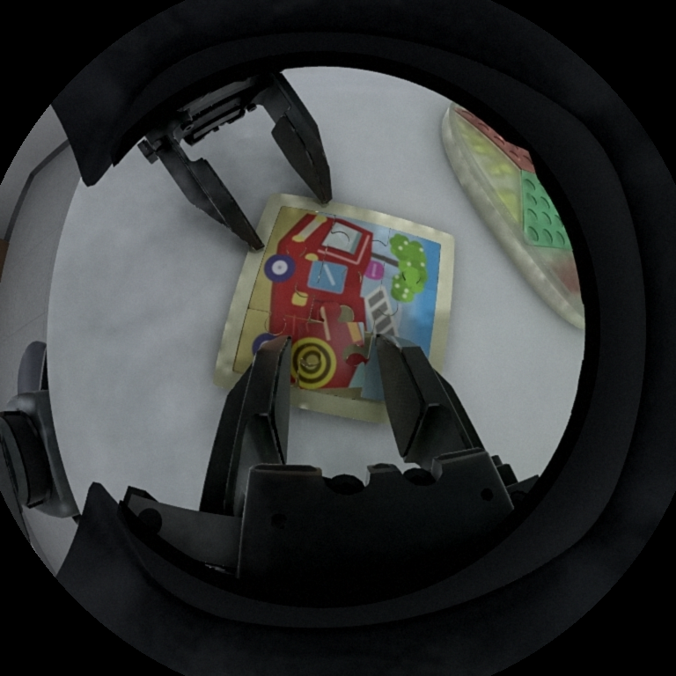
1. What's the range from the camera to the surface at x=179, y=385? Reply in plain English.
About 113 mm.
2. What's the range from the camera to the surface at x=153, y=340? Reply in plain English.
About 115 mm.
3. What's the range from the camera to the fire truck puzzle board at pixel x=238, y=311? Reply in plain English.
About 116 mm.
4. What's the range from the camera to the surface at x=384, y=91? Reply in plain English.
About 155 mm.
5. What's the range from the camera to the surface at x=575, y=333? Reply in plain English.
About 137 mm.
6. What's the range from the camera to the surface at x=290, y=238? Reply in plain English.
About 122 mm.
